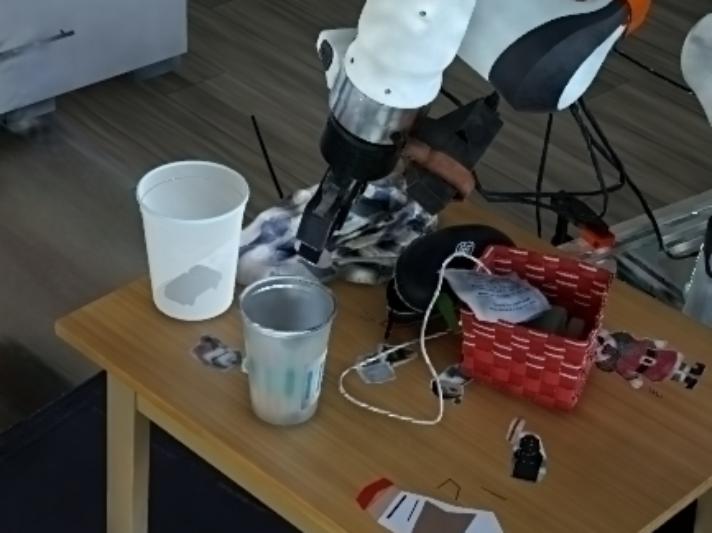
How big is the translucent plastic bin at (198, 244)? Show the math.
Real size ≈ 16.8 cm
Edge pixels: (192, 161), (192, 320)
Size in the image = 320 - 161 = 159 px
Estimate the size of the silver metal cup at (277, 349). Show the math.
Real size ≈ 14.5 cm
Edge pixels: (263, 420), (294, 274)
Size in the image = √((294 - 263)² + (420 - 274)²) = 149 px
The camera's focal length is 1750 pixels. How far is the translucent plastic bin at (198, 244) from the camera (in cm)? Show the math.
Depth = focal length × real size / size in the image = 1750 × 16.8 / 159 = 184.9 cm
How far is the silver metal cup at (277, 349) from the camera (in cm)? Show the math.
Depth = focal length × real size / size in the image = 1750 × 14.5 / 149 = 170.3 cm
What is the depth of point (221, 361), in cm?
178.2
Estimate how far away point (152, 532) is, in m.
2.346
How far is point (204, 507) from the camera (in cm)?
238.5
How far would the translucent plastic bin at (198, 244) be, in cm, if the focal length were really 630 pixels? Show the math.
Depth = focal length × real size / size in the image = 630 × 16.8 / 159 = 66.6 cm
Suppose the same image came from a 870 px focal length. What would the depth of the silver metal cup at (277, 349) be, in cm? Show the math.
Depth = focal length × real size / size in the image = 870 × 14.5 / 149 = 84.7 cm
